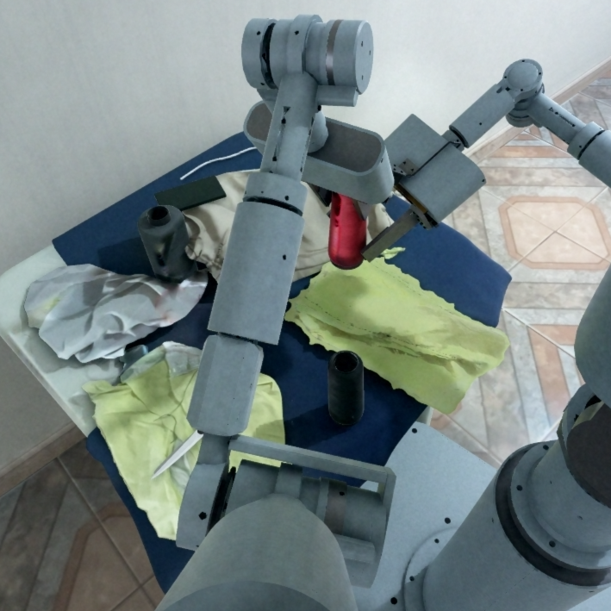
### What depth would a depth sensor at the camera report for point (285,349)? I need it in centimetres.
Depth: 87.9 centimetres.

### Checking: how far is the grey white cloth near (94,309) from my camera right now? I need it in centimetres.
90.0 centimetres.

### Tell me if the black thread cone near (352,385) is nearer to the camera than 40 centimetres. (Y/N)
N.

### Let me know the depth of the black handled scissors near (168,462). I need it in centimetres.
It's 74.1 centimetres away.

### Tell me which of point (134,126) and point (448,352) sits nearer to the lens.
Point (448,352) is in front.

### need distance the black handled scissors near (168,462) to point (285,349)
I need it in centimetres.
~25.2 centimetres

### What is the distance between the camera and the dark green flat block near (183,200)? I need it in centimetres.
About 95.8 centimetres from the camera.

